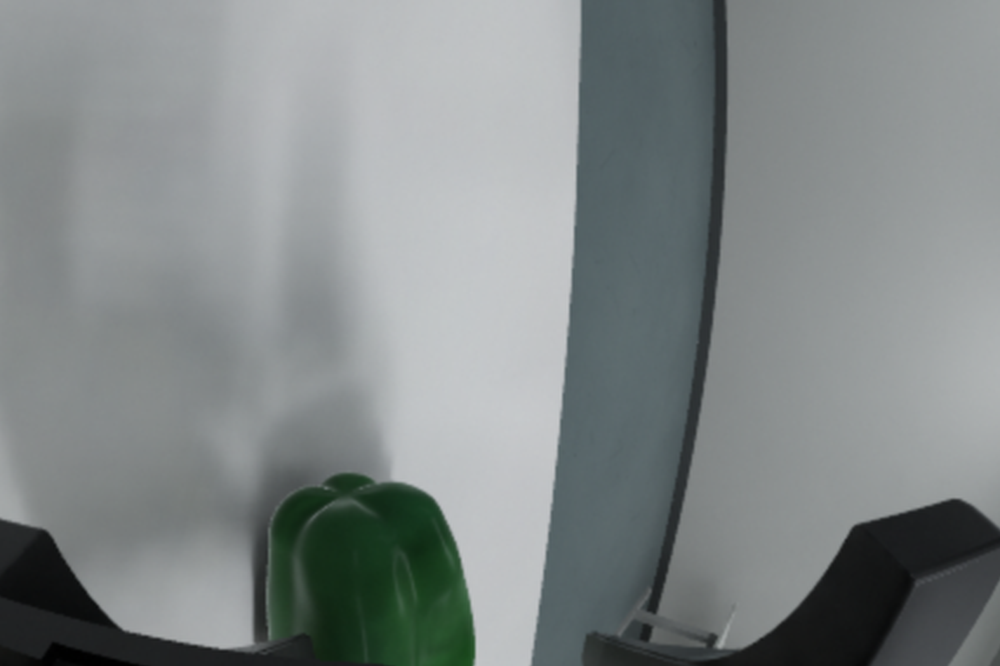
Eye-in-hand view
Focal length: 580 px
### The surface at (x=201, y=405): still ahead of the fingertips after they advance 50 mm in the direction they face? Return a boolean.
False

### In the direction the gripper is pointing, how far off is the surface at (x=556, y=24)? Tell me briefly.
Still 198 mm.

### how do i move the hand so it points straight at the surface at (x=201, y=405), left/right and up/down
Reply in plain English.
71 mm to the left and 56 mm up to line up with the surface at (x=201, y=405).

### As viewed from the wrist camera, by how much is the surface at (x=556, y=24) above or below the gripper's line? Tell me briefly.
189 mm up.

